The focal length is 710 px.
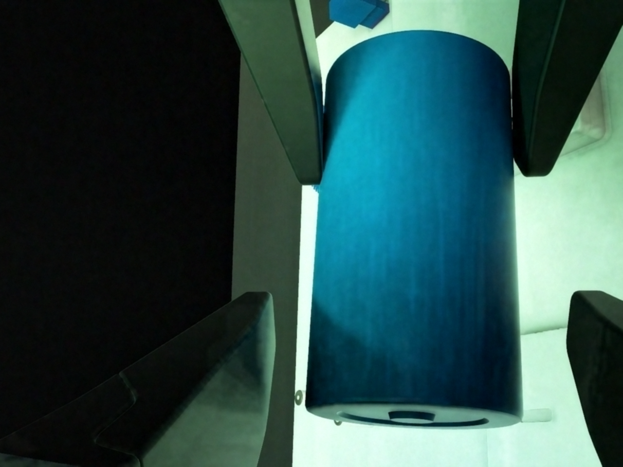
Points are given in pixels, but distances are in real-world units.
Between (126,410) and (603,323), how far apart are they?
0.200ft

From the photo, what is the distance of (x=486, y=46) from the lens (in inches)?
4.53

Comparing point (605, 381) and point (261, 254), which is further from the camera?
point (261, 254)

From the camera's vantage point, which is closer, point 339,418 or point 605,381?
point 605,381

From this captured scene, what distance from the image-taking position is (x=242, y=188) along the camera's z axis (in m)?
0.542

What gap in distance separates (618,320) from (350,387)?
0.036 m

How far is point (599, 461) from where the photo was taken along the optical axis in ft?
0.703

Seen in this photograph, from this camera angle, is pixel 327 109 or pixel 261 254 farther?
pixel 261 254

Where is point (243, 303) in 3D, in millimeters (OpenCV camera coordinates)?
(-10, 10, 104)

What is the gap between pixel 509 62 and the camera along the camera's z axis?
0.898ft

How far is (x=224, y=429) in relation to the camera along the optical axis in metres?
0.084

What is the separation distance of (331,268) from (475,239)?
0.070 feet

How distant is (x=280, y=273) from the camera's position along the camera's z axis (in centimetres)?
46.0

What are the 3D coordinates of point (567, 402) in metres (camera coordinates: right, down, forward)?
(0.082, 0.054, 0.228)

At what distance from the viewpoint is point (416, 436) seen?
303mm

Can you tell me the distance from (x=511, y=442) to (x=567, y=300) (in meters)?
0.053

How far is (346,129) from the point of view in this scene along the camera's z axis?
112mm
